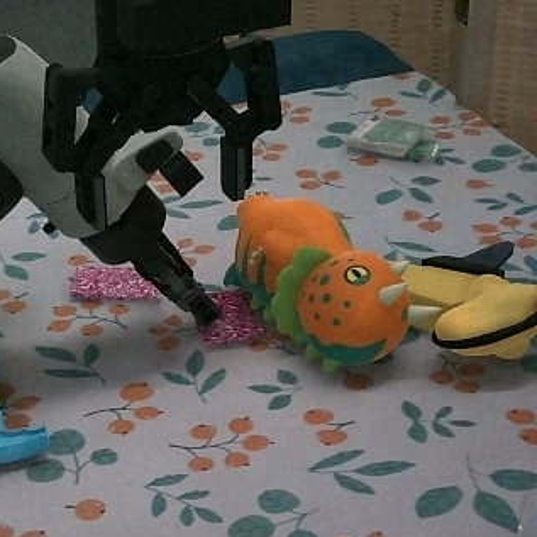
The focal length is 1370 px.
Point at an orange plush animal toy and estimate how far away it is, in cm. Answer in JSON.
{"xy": [307, 253], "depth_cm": 118.5}
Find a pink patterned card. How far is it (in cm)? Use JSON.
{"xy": [97, 276], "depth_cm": 135.4}
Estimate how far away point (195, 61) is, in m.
0.804
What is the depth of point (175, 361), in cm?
122.9
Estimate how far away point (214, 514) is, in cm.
104.9
